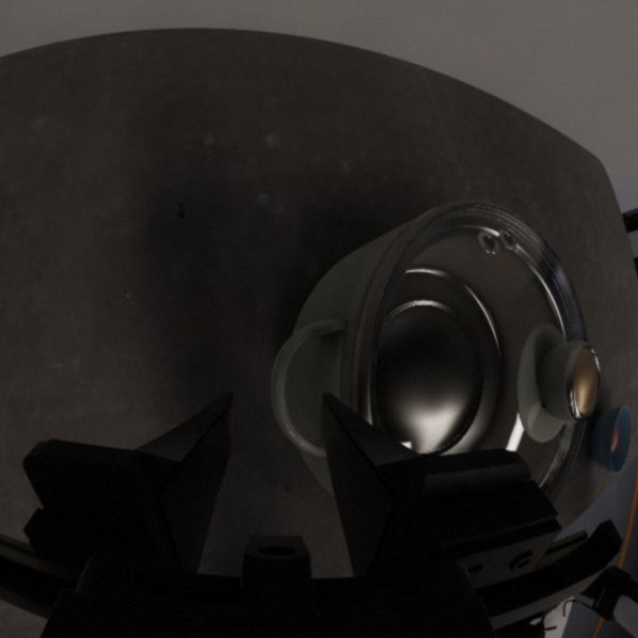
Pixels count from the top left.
pre-approach TCP alignment for the spot at [233, 99] (meters) ... left: 0.049, up: 0.201
hand move to the spot at [235, 79] (meters) ... left: 0.049, up: 0.232, forward: 0.270
side shift to align with the spot at [44, 102] (meters) ... left: 0.252
gripper advance to level with the spot at [233, 99] (meters) ... 0.255
